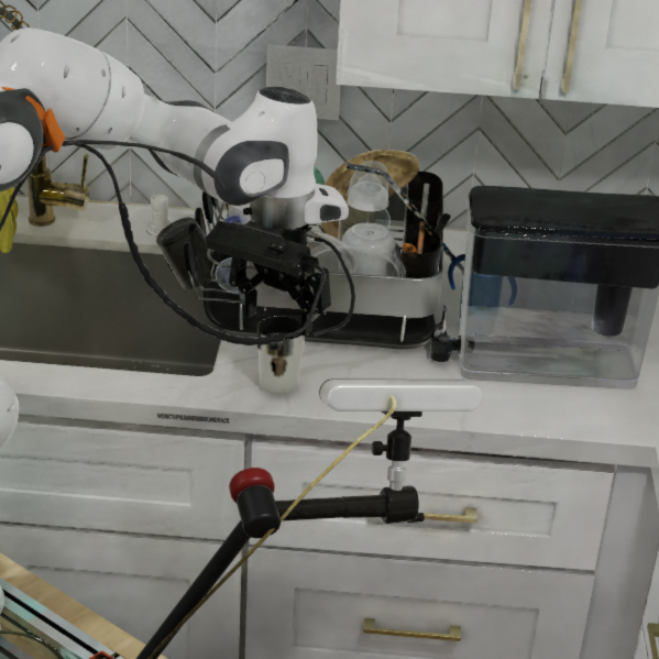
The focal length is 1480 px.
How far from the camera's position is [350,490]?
2.155 m

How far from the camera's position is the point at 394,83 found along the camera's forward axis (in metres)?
2.162

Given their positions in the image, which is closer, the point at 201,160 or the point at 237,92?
the point at 201,160

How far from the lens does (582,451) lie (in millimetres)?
2081

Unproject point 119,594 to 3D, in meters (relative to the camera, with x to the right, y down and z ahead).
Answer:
(-0.329, 0.415, 2.292)

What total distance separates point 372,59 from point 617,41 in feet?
1.134

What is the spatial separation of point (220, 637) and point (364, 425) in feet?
1.565

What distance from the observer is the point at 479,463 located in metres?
2.114

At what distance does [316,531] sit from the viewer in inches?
86.27

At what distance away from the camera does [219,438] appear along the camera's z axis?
2.131 metres

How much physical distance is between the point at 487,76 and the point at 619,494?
629 mm

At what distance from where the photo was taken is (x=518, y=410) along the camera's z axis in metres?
2.127

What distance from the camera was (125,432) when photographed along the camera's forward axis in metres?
2.134

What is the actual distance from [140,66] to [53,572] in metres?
0.862

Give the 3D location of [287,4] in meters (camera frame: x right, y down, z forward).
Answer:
(-0.068, -0.528, 2.450)

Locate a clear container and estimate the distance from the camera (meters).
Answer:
[557,326], 2.137 meters
